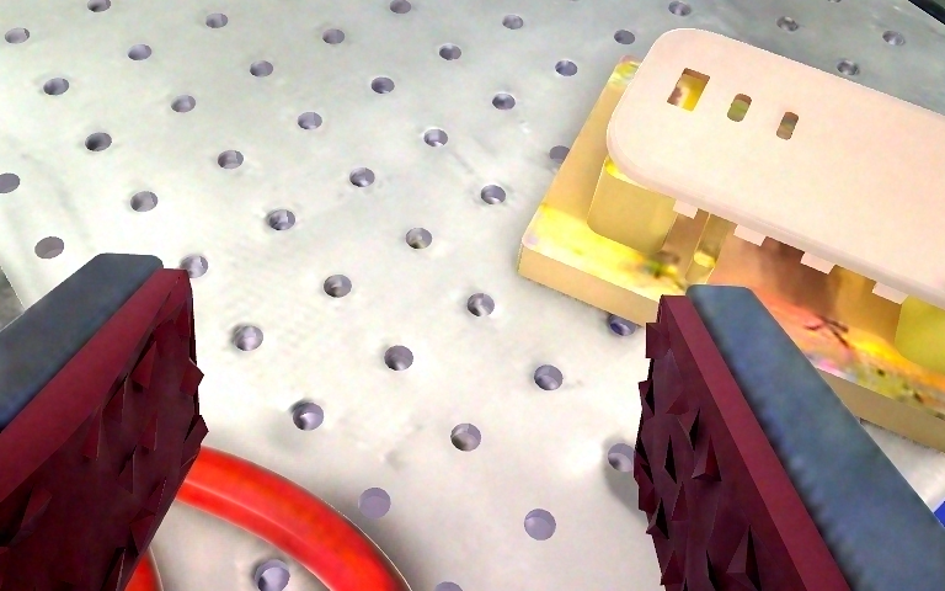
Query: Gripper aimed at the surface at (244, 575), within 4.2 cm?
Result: no
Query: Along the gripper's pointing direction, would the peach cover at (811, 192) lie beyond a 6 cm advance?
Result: yes
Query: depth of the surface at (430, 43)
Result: 25.6 cm
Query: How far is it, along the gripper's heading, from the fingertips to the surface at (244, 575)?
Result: 7.0 cm
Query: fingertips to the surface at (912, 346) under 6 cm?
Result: no
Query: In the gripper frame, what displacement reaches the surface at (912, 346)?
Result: right by 9.7 cm, down by 4.9 cm, forward by 10.8 cm
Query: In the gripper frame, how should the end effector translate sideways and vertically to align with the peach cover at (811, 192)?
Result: right by 7.2 cm, down by 1.6 cm
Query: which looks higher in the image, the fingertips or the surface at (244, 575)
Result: the fingertips
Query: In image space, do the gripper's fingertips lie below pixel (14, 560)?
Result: no
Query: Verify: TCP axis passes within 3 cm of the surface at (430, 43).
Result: yes
